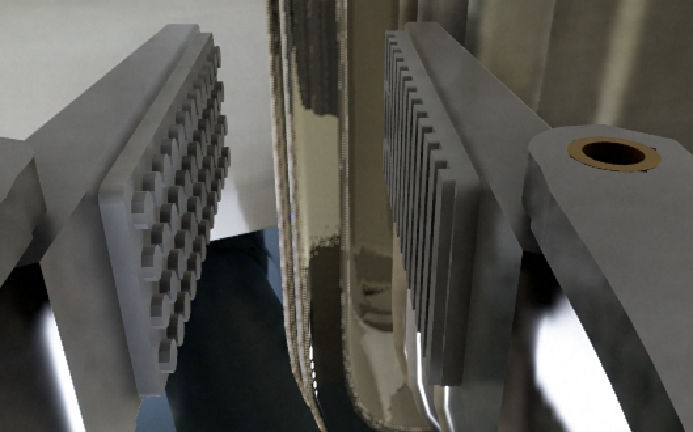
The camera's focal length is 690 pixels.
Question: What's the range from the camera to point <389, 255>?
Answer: 17.9 cm, roughly.

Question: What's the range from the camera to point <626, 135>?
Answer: 4.8 cm, roughly.

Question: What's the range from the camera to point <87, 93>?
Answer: 7.2 cm, roughly.

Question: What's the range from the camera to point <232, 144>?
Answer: 17.1 cm, roughly.

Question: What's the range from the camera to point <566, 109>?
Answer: 13.6 cm, roughly.

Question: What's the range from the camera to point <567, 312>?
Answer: 4.5 cm, roughly.

